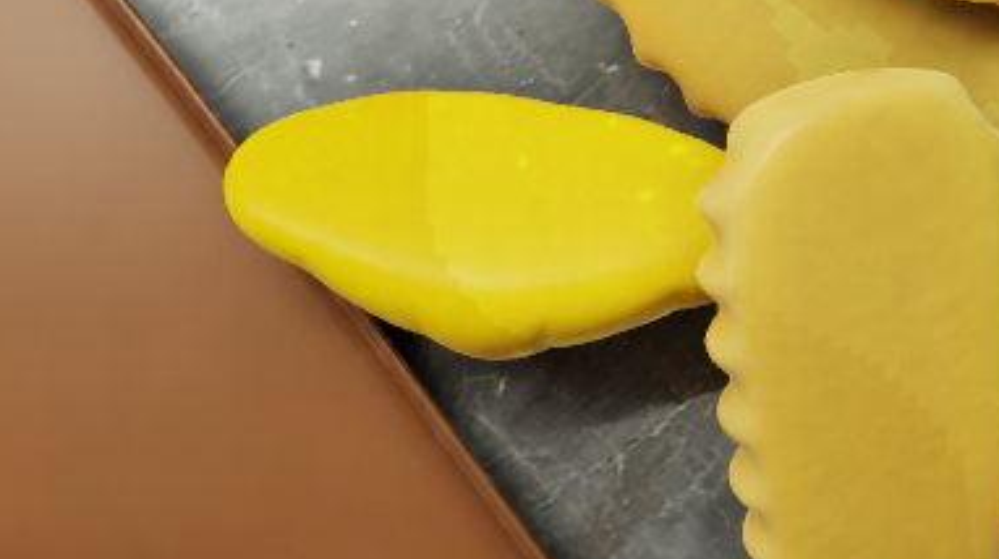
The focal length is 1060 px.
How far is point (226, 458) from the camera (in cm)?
27.2
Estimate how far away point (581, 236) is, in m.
0.232
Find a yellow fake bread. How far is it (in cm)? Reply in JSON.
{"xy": [874, 231], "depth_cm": 20.0}
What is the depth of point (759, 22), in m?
0.237
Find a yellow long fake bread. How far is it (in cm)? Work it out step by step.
Pixel: (550, 212)
Endpoints: (459, 352), (482, 94)
Size in pixels = √((482 − 459)² + (352 − 94)²) = 259 px
Actual size ≈ 6.0 cm
Distance = focal length × actual size / size in pixels = 1060 × 6.0 / 259 = 24.6 cm
